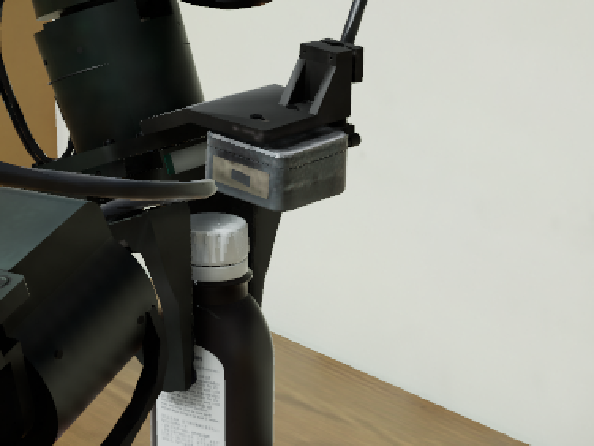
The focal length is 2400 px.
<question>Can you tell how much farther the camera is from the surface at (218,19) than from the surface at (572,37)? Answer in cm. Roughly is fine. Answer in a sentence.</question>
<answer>Relative to the camera, the surface at (218,19) is deeper than the surface at (572,37) by 31 cm.</answer>
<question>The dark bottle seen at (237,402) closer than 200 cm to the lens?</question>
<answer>yes</answer>
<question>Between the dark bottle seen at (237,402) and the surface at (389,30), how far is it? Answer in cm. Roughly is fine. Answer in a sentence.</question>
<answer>Taking depth into account, the surface at (389,30) and the dark bottle seen at (237,402) are 57 cm apart.</answer>
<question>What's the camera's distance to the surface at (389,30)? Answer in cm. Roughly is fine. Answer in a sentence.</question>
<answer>Seen from the camera, the surface at (389,30) lies at a depth of 149 cm.</answer>
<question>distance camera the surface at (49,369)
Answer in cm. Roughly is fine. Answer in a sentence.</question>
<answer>Measured from the camera, the surface at (49,369) is 75 cm away.</answer>
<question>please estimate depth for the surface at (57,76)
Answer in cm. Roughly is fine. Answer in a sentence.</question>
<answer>Looking through the camera, the surface at (57,76) is about 95 cm away.</answer>
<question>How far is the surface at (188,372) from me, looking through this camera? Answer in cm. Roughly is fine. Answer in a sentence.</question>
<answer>Seen from the camera, the surface at (188,372) lies at a depth of 95 cm.</answer>
